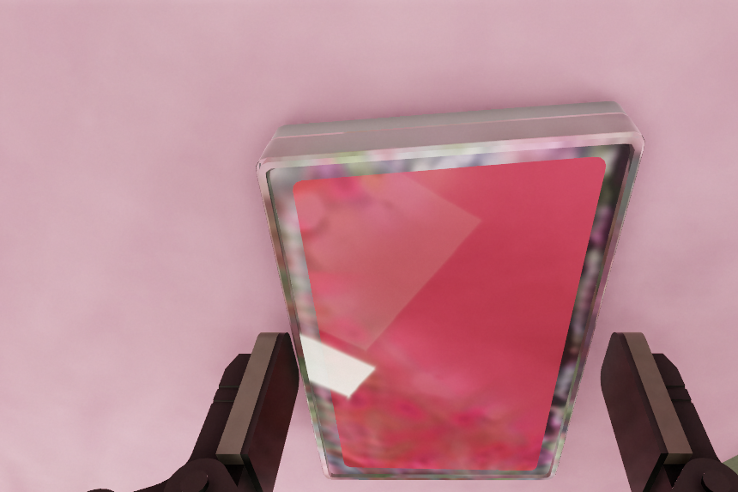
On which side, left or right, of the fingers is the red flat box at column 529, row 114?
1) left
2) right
2
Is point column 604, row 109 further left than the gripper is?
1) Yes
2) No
2
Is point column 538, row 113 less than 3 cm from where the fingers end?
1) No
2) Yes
1
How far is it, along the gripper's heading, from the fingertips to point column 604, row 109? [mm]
6 mm
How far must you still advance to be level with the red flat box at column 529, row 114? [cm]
0.6 cm
